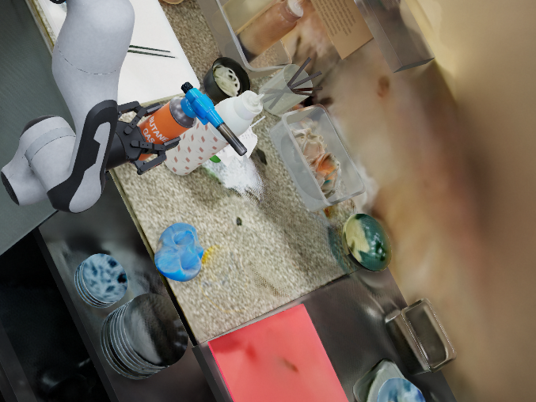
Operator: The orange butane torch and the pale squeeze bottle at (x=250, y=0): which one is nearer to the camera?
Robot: orange butane torch
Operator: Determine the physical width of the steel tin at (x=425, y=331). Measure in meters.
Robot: 0.12
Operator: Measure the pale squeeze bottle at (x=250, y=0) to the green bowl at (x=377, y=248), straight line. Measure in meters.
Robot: 0.63
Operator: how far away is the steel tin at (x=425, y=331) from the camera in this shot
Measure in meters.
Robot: 2.56
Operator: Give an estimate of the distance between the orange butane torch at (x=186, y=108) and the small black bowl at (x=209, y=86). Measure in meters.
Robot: 0.38
